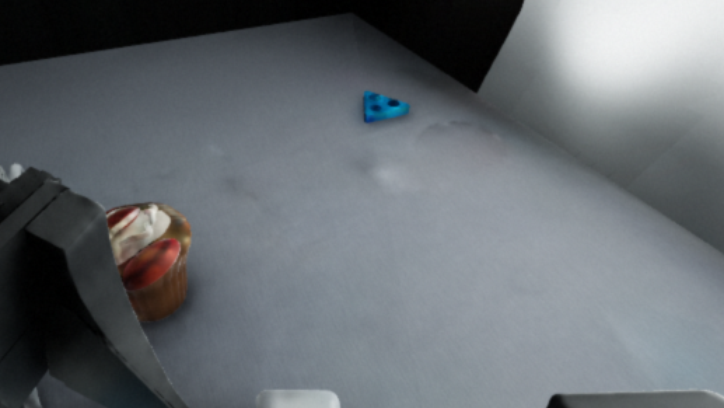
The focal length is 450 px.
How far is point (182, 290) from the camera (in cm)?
28.5
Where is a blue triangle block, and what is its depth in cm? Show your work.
Pixel: (397, 108)
Endpoints: (364, 107), (409, 107)
Size in the image = 409 - 364 = 45 px
Real size: about 4.7 cm
Distance = focal length * real size / size in the image = 450 * 4.7 / 45 = 47.0 cm
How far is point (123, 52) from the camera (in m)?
0.570
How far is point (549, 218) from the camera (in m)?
0.359
